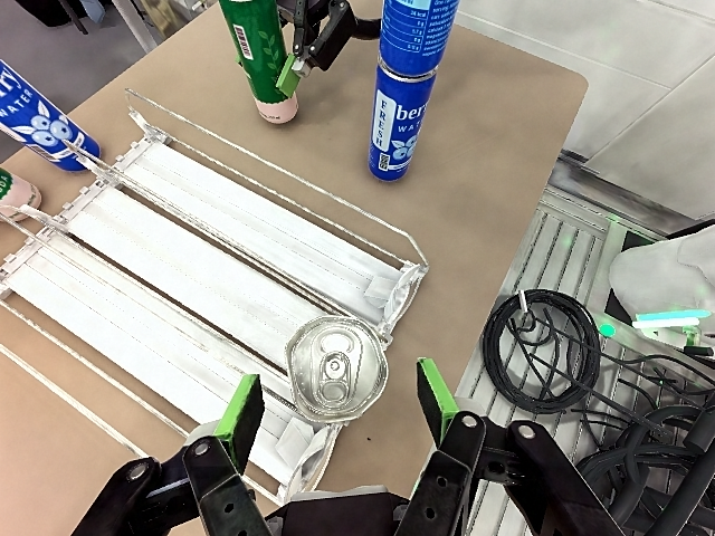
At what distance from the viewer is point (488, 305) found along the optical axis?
0.288m

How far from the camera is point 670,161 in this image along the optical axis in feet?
4.083

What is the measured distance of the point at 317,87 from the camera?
1.271 feet

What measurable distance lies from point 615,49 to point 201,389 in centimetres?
173.6

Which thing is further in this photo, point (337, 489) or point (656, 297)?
point (656, 297)

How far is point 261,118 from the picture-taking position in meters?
0.365

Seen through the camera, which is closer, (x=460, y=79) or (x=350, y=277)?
(x=350, y=277)

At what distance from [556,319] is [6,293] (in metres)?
0.698

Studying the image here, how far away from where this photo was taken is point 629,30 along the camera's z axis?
3.292 ft

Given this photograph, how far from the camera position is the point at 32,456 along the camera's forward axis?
0.232 m

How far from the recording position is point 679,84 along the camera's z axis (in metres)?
1.035

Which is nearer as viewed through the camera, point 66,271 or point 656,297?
point 66,271

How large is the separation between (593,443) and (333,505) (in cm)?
47.5

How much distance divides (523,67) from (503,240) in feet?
1.016

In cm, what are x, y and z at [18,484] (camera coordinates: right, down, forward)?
(-28.7, 18.3, 22.5)

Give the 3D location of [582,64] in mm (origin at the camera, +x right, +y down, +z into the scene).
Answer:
(970, -879, 1146)

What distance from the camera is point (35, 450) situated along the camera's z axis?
233mm

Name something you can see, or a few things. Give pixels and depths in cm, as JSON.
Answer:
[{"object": "water can", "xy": [409, 101], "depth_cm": 22.9}, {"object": "white can rack", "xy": [266, 321], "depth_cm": 26.6}]
